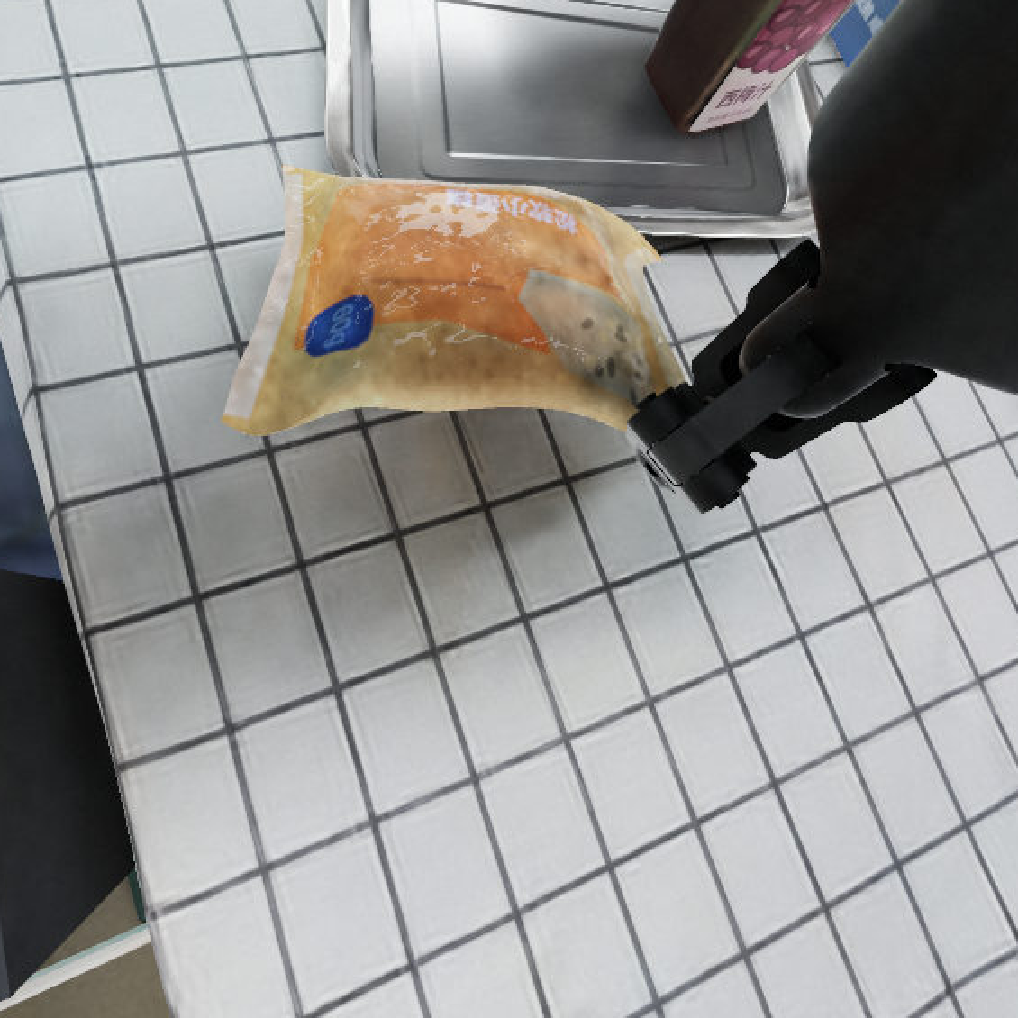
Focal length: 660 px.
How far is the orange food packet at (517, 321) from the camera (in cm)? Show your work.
True span ≈ 14.1 cm
Endpoints: (264, 299), (664, 334)
Span in the image = √((664 - 264)² + (334 - 299)²) = 402 px
Depth = focal length · true span / span in the image = 660 · 14.1 / 402 = 23.1 cm
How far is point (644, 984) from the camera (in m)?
0.238
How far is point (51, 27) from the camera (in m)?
0.296
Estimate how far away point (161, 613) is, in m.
0.240
